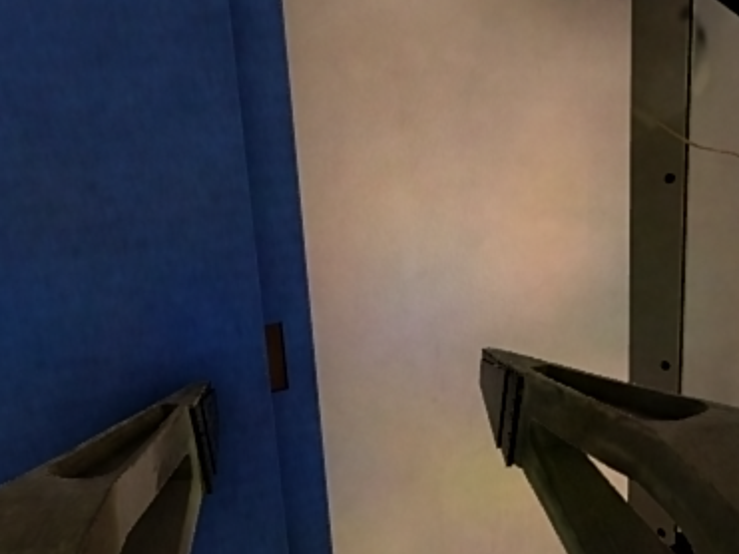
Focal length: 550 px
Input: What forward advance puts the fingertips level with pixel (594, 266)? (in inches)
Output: 5.2 inches more.
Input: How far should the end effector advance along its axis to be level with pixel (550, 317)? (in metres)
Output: 0.117 metres more.
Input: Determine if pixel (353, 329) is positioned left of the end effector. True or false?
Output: False.
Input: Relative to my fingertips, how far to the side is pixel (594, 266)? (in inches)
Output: Just about 5.4 inches right.
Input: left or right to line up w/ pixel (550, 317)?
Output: It's right for pixel (550, 317).
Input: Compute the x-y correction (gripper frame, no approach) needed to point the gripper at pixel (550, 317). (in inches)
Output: Go 4.4 inches right and 1.5 inches down.
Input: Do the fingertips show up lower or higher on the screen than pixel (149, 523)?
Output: In the photo, the fingertips appear higher than pixel (149, 523).
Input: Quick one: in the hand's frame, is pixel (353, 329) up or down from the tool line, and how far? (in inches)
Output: Move the gripper 1.0 inches down.
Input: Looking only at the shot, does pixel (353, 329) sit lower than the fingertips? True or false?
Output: False.
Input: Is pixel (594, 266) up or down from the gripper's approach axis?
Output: You'd move down.
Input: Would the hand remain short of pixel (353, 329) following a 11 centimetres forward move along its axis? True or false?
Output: False.
